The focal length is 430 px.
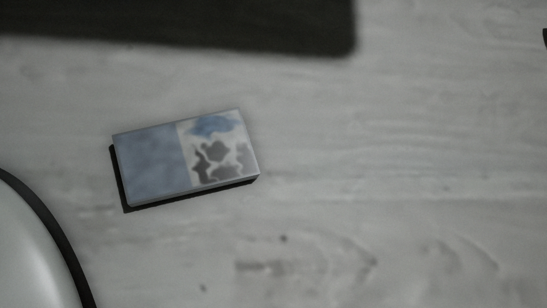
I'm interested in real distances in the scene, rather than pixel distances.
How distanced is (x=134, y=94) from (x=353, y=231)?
180mm

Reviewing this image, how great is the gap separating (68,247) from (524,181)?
0.331 m

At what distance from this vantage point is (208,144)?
0.925 ft

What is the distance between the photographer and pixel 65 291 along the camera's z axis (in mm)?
243

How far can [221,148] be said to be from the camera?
0.928 ft

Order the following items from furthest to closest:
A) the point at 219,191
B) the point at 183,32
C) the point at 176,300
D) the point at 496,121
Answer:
1. the point at 496,121
2. the point at 183,32
3. the point at 219,191
4. the point at 176,300

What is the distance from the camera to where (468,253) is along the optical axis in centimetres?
31.1

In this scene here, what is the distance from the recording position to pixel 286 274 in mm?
286

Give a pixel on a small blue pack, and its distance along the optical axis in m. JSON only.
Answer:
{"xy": [190, 168], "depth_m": 0.276}

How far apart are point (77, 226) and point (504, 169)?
1.025 feet

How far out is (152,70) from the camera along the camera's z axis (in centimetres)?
30.3

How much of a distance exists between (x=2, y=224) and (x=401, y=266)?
0.254 metres

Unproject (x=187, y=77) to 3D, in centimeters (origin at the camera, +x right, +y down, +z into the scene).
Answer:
(-6.2, -5.5, 30.6)

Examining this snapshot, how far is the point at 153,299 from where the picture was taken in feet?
0.881

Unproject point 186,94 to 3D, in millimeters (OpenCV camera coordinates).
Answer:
(-62, -42, 303)

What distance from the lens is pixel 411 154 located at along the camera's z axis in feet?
1.056

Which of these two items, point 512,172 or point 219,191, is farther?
point 512,172

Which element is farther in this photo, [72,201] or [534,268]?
[534,268]
